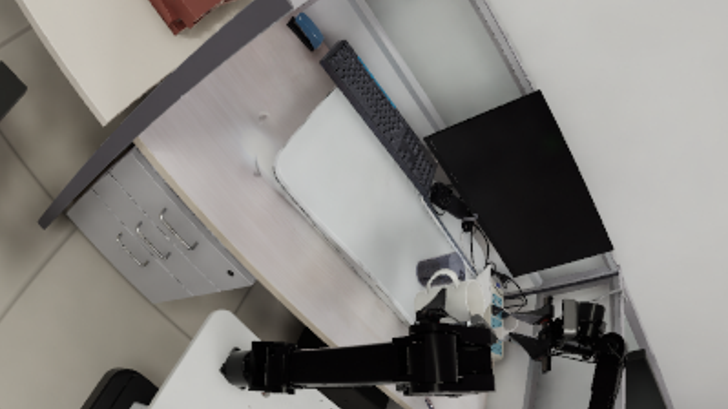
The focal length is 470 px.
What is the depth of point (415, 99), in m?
1.226
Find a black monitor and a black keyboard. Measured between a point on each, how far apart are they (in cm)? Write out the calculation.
Black monitor: at (517, 161), depth ≈ 115.7 cm
Black keyboard: at (360, 88), depth ≈ 112.1 cm
Offset across the image ≈ 42.8 cm
Depth offset = 115.7 - 112.1 = 3.6 cm
Total distance = sqrt(offset across the image^2 + depth offset^2) = sqrt(42.8^2 + 3.6^2) = 43.0 cm
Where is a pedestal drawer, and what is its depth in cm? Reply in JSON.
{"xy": [154, 289], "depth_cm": 114.4}
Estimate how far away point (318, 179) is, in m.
0.944
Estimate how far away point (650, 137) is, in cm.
114.8
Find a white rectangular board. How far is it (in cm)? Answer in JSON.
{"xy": [382, 210], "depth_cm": 109.3}
